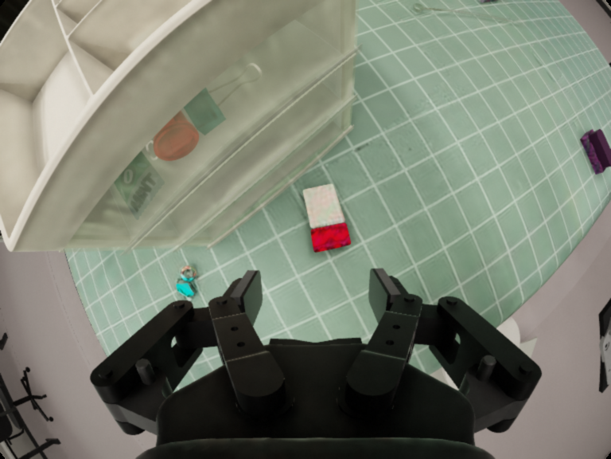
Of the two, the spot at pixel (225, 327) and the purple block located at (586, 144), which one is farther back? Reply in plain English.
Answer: The purple block located at (586, 144) is the farther one.
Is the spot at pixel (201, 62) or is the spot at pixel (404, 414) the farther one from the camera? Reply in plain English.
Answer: The spot at pixel (201, 62) is the farther one.
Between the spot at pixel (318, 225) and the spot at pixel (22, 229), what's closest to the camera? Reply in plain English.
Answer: That's the spot at pixel (22, 229).
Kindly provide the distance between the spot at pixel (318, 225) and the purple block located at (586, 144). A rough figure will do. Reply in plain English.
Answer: My estimate is 17 inches.
